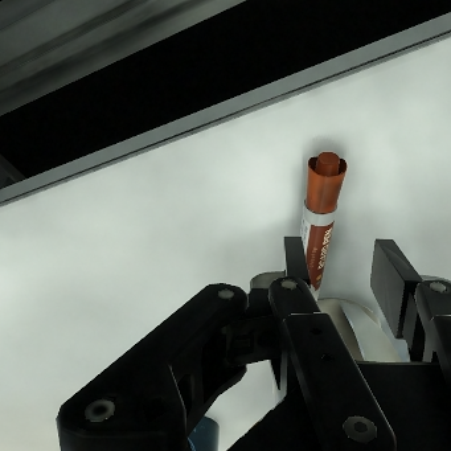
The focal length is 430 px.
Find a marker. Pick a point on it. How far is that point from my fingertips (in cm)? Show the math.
Where the fingertips would meet: at (336, 260), depth ≈ 17.3 cm
Marker: at (329, 164), depth ≈ 20.1 cm
Ahead = object depth − fingertip depth = 20.1 − 17.3 = 2.8 cm
Right of the fingertips ≈ 0.2 cm
Down from the fingertips ≈ -4.2 cm
Straight-line distance = √(ahead² + right² + down²) = √(2.8² + 0.2² + (-4.2)²) = 5.1 cm
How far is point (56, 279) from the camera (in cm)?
28.8
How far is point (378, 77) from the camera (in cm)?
18.2
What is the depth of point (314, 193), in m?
0.212
